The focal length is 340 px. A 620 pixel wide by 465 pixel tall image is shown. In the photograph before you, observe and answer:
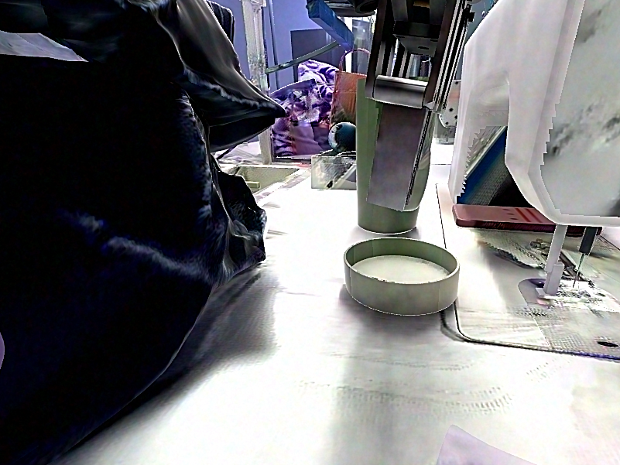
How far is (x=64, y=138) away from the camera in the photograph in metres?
0.14

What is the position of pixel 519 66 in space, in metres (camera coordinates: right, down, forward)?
(0.158, -0.123, 0.248)

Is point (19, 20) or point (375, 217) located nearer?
point (19, 20)

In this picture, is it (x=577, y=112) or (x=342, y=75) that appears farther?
(x=342, y=75)

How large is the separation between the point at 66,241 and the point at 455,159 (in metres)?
0.55

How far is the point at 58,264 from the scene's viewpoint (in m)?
0.14

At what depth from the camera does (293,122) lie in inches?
45.74

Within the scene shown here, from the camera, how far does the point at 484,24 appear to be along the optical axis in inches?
14.86

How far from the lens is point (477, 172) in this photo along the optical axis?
1.594 ft

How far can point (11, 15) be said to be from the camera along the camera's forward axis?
0.491 feet

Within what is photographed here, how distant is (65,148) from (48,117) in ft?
0.04

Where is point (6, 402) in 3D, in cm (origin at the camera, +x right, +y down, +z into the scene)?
(-11.6, 6.6, 13.6)

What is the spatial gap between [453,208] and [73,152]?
0.44 metres

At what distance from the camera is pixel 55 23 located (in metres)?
0.15

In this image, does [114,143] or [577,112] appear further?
[577,112]

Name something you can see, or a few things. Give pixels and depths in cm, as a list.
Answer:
- pink box [536, 219]: 40.1 cm
- thread stand [330, 22]: 63.5 cm
- slide plate [584, 333]: 20.6 cm

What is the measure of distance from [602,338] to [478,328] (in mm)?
77

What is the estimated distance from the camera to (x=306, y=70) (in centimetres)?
127.0
